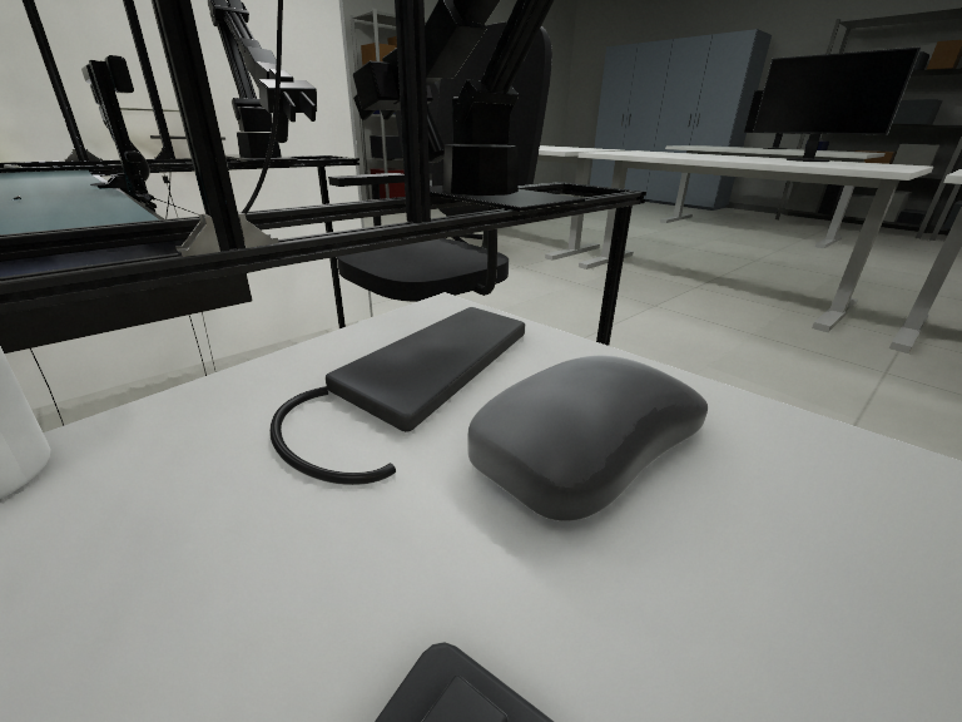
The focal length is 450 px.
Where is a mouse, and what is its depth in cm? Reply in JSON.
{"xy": [527, 444], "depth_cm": 16.3}
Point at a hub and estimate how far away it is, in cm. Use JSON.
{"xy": [436, 350], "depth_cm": 27.3}
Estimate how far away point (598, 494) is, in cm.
15.7
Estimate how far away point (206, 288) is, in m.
0.376
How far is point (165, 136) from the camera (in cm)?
124.1
